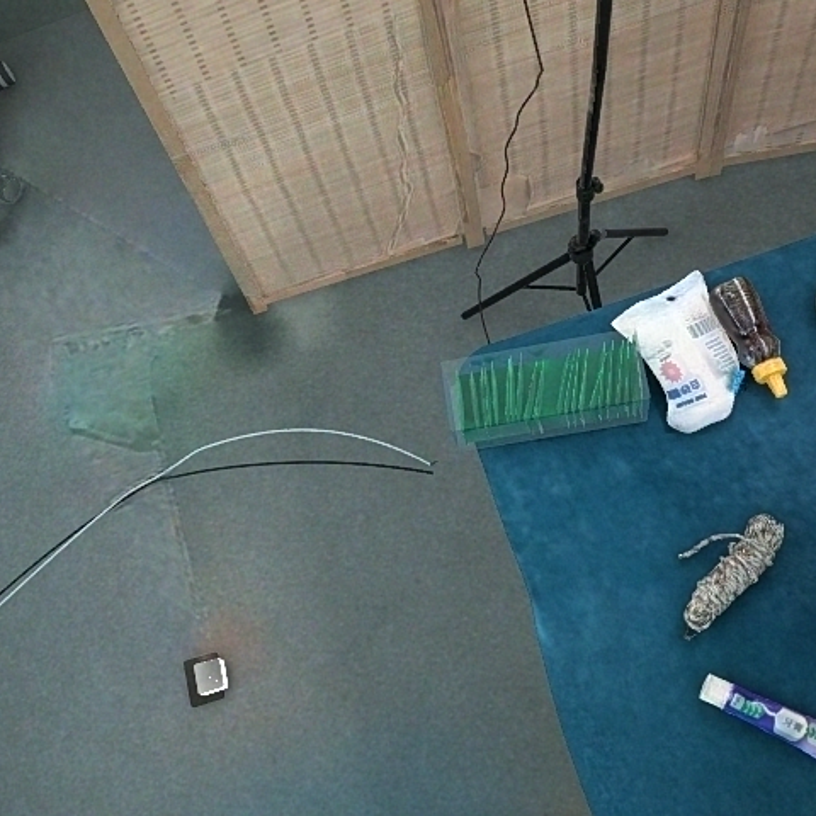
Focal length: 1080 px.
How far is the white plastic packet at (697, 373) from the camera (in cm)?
142.5
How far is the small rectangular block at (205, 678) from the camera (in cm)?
216.0
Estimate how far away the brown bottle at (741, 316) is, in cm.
142.4
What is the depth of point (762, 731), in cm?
127.7
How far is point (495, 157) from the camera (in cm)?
213.2
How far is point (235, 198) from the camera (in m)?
2.04
